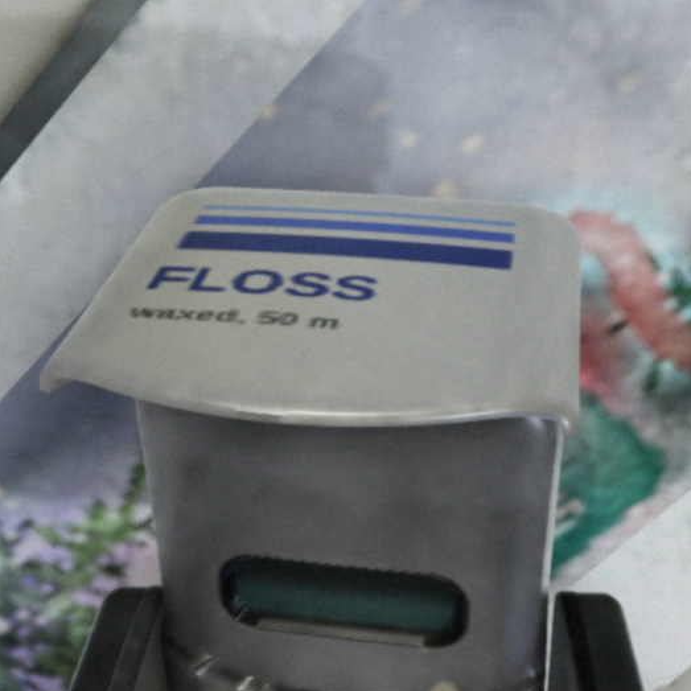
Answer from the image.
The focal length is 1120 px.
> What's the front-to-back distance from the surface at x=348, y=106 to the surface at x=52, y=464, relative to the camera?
Roughly 24 millimetres.
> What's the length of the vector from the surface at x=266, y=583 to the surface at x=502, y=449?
Roughly 29 millimetres.
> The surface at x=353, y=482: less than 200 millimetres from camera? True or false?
True.
